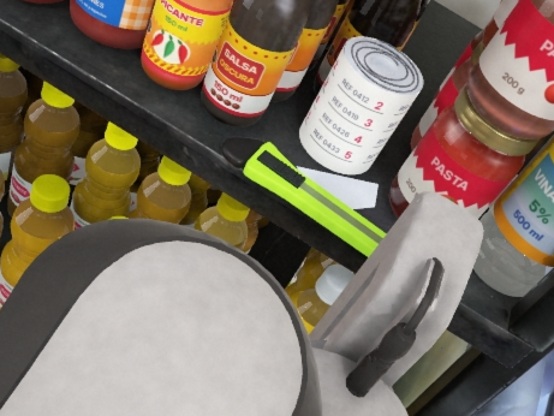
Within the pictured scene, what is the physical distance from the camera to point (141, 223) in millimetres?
210

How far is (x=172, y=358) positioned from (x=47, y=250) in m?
0.052

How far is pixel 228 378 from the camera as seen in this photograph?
176mm

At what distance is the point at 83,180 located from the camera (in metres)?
0.732

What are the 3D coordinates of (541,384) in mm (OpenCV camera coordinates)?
(222, 148, 578)

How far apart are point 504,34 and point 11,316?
30.8cm

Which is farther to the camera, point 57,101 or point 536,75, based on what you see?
point 57,101

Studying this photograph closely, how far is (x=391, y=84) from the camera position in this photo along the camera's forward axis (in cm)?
43.7

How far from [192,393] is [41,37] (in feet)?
1.167

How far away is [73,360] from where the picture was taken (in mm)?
166

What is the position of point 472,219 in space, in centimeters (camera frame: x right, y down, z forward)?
(9.3, 0.5, 32.6)

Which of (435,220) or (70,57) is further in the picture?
(70,57)

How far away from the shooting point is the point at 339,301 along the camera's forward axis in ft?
1.250

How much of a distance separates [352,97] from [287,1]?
0.248 feet

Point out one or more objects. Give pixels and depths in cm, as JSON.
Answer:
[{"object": "white cylinder", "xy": [368, 104], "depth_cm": 43.8}, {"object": "green box cutter", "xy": [256, 154], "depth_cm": 44.7}, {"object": "tomato jar", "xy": [538, 39], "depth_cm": 36.0}]

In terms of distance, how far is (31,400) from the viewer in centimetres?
16.0

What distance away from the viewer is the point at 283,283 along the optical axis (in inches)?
34.96

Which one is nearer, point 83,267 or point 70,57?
point 83,267
